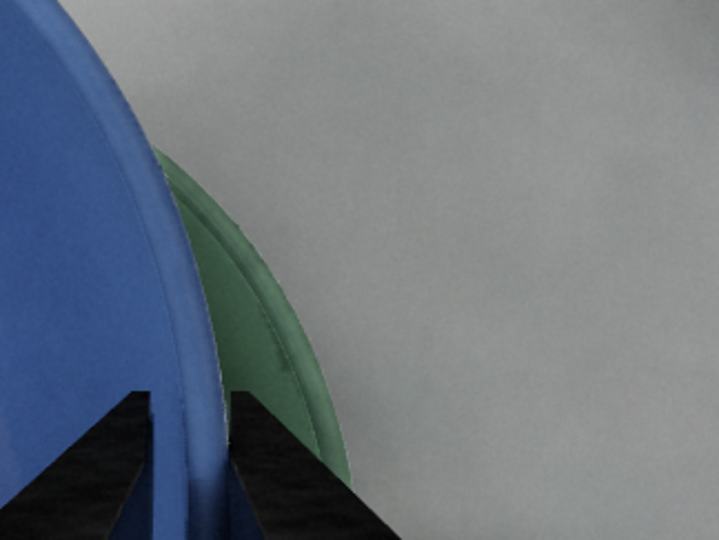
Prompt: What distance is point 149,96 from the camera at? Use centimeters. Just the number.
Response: 26.5

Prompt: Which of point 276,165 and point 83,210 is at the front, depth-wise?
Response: point 83,210

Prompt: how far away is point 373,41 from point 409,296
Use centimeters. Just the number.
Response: 4.2

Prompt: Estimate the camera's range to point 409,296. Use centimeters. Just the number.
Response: 25.5

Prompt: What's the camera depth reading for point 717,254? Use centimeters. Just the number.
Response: 25.3

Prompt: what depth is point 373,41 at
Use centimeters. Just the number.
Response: 26.4

